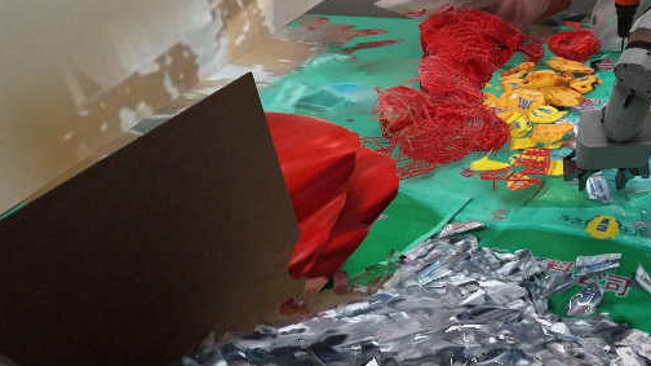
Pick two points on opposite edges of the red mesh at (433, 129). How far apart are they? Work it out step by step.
Actual size ≈ 11.3 cm
Opposite edges: (395, 137), (464, 124)
Size in the image = √((464 − 395)² + (137 − 124)²) = 70 px
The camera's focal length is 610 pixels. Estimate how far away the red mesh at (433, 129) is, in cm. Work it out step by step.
Depth = focal length × actual size ÷ size in the image = 610 × 11.3 ÷ 70 = 98.5 cm
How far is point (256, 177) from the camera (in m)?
0.641
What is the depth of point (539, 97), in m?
1.080
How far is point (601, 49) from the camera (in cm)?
122.3
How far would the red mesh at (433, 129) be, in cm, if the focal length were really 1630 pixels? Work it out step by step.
Depth = focal length × actual size ÷ size in the image = 1630 × 11.3 ÷ 70 = 263.1 cm
